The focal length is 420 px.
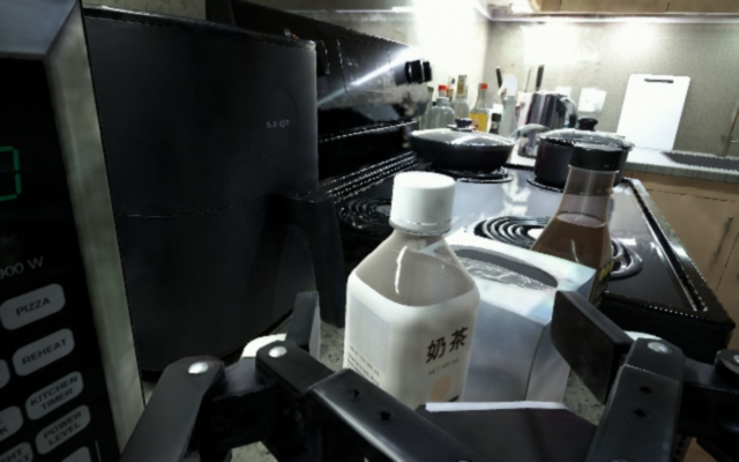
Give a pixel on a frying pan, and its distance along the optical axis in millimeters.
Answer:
(428,151), 986 millimeters

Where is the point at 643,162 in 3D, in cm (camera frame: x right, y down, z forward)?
(111.7, -28.0, 171.4)

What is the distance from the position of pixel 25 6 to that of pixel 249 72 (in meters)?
0.226

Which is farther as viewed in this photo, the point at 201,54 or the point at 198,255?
the point at 198,255

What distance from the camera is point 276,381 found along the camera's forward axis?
98mm

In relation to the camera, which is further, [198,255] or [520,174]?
[520,174]

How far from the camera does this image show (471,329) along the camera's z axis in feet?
0.723

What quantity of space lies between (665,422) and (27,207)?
168 mm

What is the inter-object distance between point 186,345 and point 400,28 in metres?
1.170

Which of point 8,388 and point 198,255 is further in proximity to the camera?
point 198,255

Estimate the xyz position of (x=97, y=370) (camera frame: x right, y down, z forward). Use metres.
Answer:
(-0.100, 0.051, 0.154)

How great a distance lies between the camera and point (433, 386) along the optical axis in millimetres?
215

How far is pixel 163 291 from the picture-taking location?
0.334 meters

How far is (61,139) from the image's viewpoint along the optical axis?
0.419 feet

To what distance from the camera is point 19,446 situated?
0.135 meters

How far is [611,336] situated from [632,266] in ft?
1.599

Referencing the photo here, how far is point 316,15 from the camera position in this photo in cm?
87.3

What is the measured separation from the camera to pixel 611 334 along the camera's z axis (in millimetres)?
124
